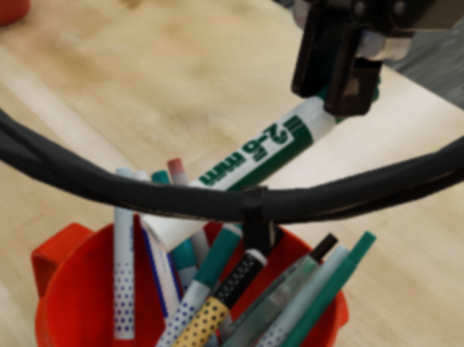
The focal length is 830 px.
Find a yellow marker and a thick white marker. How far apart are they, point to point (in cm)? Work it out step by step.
Yellow marker: at (192, 342), depth ≈ 39.9 cm
Thick white marker: at (310, 119), depth ≈ 33.9 cm
Gap in the image plane ≈ 11.0 cm
Depth gap = 39.9 − 33.9 = 6.0 cm
Total distance = √(gap in the image plane² + depth gap²) = √(11.0² + 6.0²) = 12.5 cm
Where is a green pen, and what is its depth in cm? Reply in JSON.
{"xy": [310, 322], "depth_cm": 38.6}
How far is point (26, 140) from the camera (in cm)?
15.4
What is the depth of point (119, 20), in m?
0.773
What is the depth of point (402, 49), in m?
0.319
